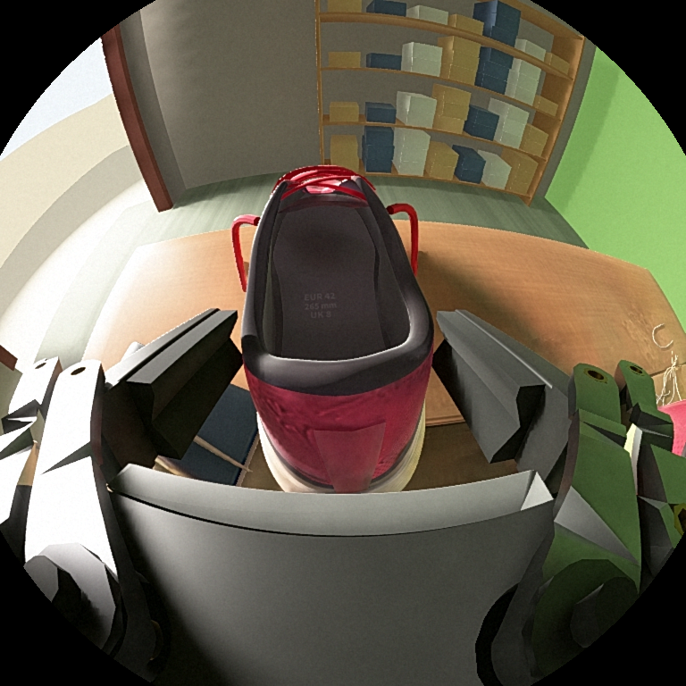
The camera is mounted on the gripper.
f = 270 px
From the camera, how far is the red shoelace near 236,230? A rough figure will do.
6in

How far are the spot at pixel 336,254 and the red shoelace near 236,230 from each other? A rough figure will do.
4in

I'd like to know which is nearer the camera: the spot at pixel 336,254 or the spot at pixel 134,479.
The spot at pixel 134,479

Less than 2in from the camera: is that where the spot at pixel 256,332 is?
No

